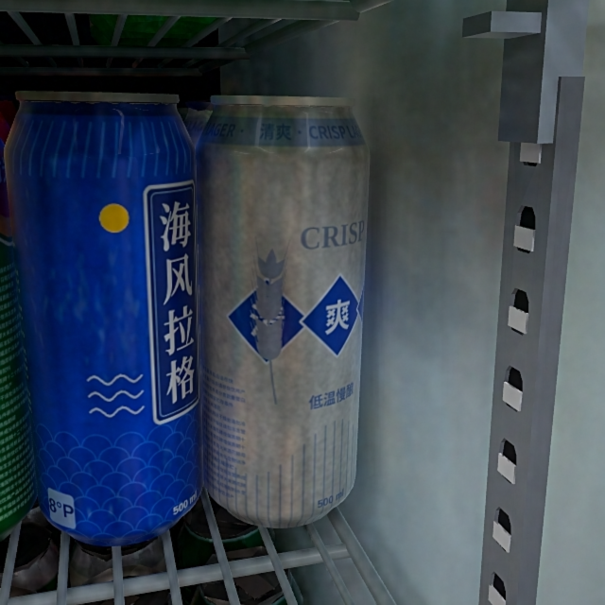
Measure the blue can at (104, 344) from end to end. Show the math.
Actual size ≈ 16.0 cm
Edge pixels: (98, 92), (109, 546)
Size in the image = √((109 - 98)² + (546 - 92)²) = 454 px
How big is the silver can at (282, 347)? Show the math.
Actual size ≈ 16.1 cm
Edge pixels: (282, 96), (282, 528)
Size in the image = 528 - 96 = 432 px
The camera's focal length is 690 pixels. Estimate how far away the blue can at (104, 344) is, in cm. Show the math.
Distance = focal length · actual size / size in the image = 690 · 16.0 / 454 = 24.3 cm
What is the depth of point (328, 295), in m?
0.25
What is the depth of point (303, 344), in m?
0.25
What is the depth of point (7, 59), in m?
0.52
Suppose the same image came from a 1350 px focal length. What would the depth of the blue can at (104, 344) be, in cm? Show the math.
Distance = focal length · actual size / size in the image = 1350 · 16.0 / 454 = 47.6 cm
